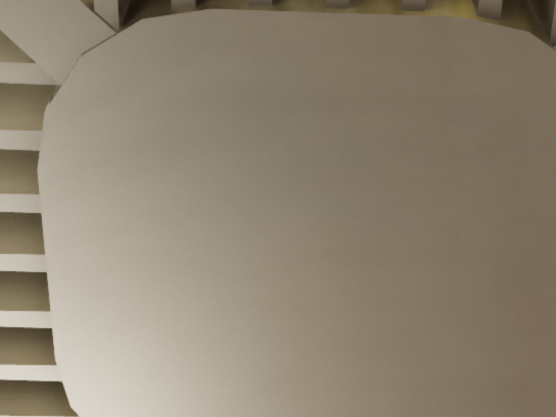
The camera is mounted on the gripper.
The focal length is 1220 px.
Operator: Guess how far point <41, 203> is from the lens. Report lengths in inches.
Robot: 2.5 inches
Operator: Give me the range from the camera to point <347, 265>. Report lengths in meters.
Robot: 0.065 meters
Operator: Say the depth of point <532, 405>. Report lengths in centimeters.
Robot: 6.9 centimeters
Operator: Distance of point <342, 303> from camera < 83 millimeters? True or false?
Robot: True
